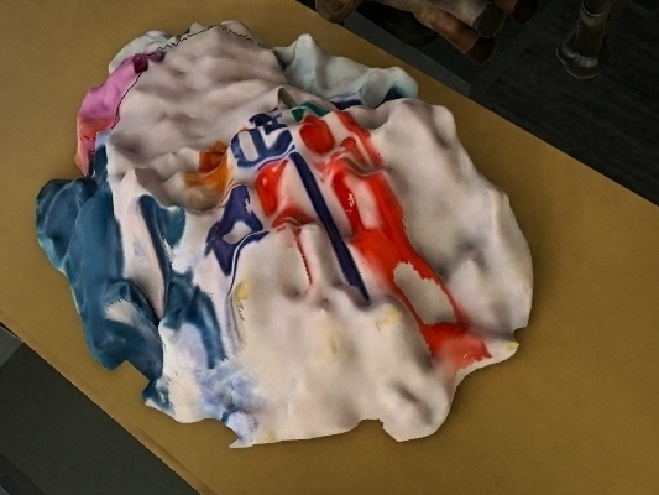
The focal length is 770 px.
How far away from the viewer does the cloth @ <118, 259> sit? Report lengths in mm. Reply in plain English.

The distance between the lens and the cloth @ <118, 259> is 663 mm.

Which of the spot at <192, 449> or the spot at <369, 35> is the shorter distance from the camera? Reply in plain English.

Of the spot at <192, 449> and the spot at <369, 35>, the one in front from the camera's view is the spot at <192, 449>.

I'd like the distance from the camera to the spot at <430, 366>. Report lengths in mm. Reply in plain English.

The spot at <430, 366> has a depth from the camera of 645 mm.

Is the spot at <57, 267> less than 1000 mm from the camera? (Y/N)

Y

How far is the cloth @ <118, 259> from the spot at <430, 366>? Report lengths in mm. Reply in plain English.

The straight-line distance between the cloth @ <118, 259> and the spot at <430, 366> is 284 mm.

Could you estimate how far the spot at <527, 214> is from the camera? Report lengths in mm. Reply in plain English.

The distance from the camera to the spot at <527, 214> is 724 mm.

